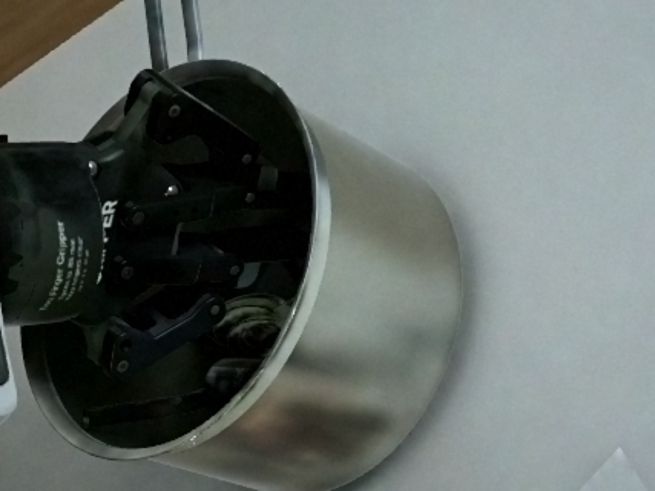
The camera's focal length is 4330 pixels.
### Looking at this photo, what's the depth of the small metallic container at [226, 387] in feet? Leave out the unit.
6.1

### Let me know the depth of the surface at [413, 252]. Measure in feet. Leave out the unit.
5.9

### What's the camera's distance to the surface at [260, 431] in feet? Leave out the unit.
5.8

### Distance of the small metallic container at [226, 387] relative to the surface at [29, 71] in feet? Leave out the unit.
0.9

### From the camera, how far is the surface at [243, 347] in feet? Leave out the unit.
6.2

